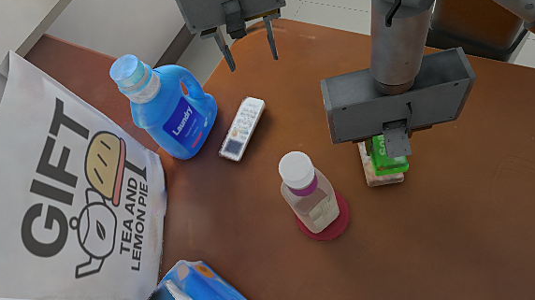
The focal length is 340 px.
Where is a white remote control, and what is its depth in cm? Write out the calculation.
Pixel: (252, 116)
Endpoints: (228, 158), (256, 99)
Size in pixels = √((256 − 228)² + (158 − 99)²) = 65 px
Physical size ≈ 13.2 cm
Distance = focal length × physical size ÷ size in pixels = 340 × 13.2 ÷ 65 = 69.0 cm
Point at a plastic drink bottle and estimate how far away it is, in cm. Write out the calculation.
Pixel: (307, 200)
Endpoints: (294, 212), (330, 186)
Size in pixels = √((330 − 294)² + (212 − 186)²) = 44 px
Physical size ≈ 6.1 cm
Distance = focal length × physical size ÷ size in pixels = 340 × 6.1 ÷ 44 = 47.1 cm
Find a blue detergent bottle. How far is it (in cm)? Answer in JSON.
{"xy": [151, 112], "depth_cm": 56.4}
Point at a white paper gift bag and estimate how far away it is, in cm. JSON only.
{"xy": [101, 235], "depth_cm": 49.5}
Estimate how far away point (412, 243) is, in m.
0.513
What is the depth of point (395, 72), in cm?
32.2
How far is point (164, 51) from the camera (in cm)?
185.8
